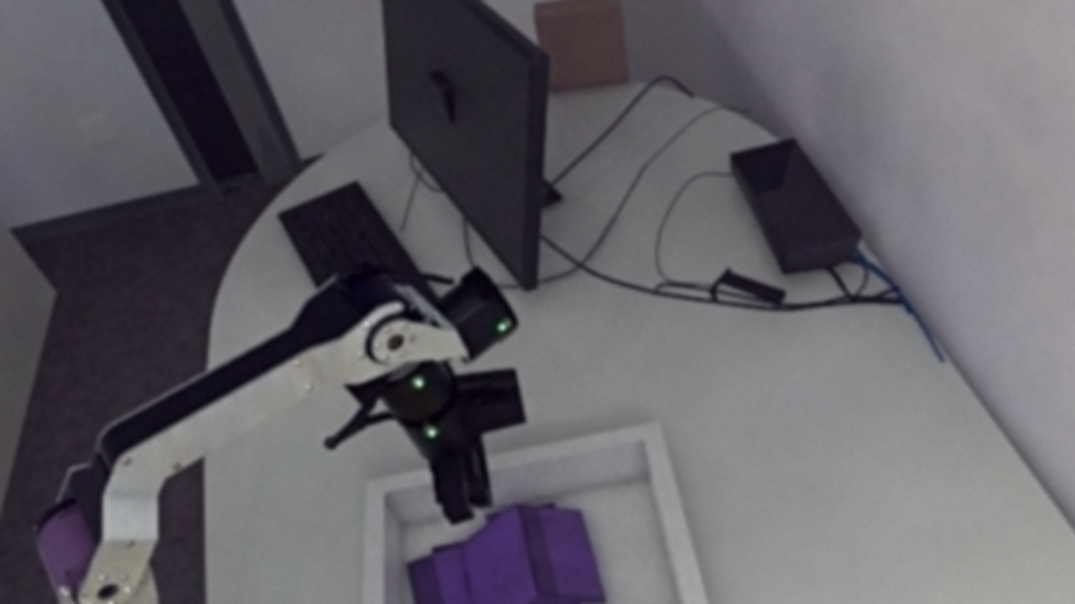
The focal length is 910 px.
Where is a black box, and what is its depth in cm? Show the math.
Pixel: (783, 181)
Opposite edges: (758, 223), (830, 187)
Apparent size = √((830 − 758)² + (223 − 187)²) = 80 px
True size ≈ 11.9 cm
Distance from the camera = focal length × true size ÷ apparent size = 910 × 11.9 ÷ 80 = 135.4 cm
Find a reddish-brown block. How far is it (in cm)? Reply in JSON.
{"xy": [593, 32], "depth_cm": 163.9}
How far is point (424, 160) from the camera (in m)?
1.513
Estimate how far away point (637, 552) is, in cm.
102.4
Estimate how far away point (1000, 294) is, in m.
1.008
